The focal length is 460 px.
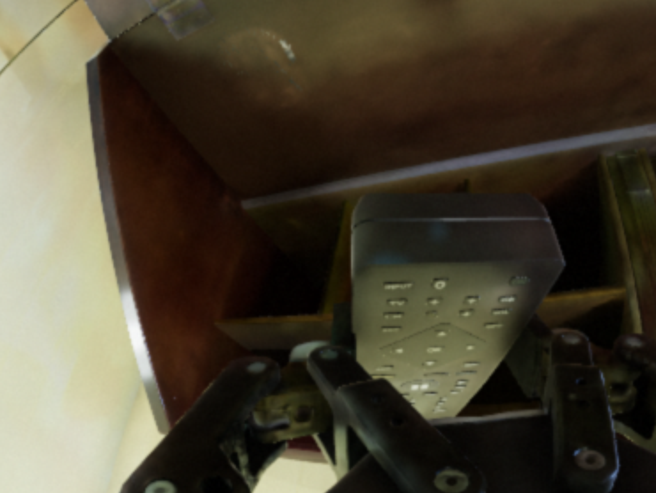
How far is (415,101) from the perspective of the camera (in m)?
0.346

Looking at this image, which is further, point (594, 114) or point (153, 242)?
point (153, 242)

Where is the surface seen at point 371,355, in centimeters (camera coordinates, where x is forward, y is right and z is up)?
(15.0, 1.4, -3.6)

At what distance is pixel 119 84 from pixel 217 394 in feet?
1.135

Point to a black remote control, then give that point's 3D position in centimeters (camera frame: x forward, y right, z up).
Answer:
[410, 316], at (12.8, 2.3, -2.0)

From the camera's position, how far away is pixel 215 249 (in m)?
0.451

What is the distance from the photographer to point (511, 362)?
14.7 centimetres

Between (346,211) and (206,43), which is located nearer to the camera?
(206,43)

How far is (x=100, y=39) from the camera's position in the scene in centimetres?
82.2

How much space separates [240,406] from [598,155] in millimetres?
362

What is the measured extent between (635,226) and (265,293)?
1.239 ft

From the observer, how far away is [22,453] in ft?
1.973

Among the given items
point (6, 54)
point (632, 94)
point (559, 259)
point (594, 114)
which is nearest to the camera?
point (559, 259)

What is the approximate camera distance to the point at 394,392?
0.094m

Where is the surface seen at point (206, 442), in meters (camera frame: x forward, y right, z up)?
(0.085, -0.024, -0.039)

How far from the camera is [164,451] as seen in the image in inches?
3.19

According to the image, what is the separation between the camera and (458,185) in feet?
1.331

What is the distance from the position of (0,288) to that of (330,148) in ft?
1.942
